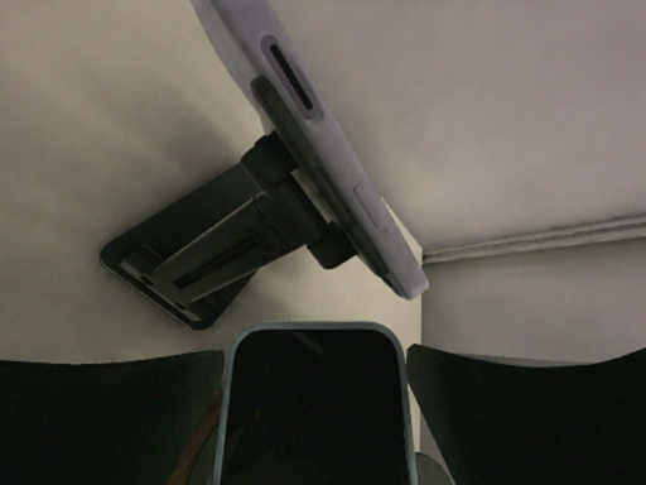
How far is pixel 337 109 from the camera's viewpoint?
302 millimetres

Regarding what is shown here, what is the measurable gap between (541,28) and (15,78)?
38.6cm

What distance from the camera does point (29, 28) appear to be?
10.9cm

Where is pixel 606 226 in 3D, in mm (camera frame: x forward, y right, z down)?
(338, 451, -25)

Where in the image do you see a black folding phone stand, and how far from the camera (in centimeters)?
[203,273], 10.2 centimeters

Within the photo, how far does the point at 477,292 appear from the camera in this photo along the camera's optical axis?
16.60 inches

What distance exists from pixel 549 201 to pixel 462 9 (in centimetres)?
31.7

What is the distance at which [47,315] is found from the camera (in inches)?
3.76

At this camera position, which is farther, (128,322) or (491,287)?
(491,287)

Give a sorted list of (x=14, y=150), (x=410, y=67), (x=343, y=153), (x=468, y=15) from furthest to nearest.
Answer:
(x=410, y=67), (x=468, y=15), (x=14, y=150), (x=343, y=153)

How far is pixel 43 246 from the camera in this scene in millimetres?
98

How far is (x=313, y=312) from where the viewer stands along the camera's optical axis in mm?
209

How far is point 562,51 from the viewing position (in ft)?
0.682

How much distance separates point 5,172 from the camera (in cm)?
9.5

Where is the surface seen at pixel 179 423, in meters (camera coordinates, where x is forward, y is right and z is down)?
(0.075, -0.051, 0.064)

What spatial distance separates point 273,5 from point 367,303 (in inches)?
14.04

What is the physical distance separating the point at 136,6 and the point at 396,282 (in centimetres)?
24.9

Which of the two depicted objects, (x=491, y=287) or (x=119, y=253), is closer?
(x=119, y=253)
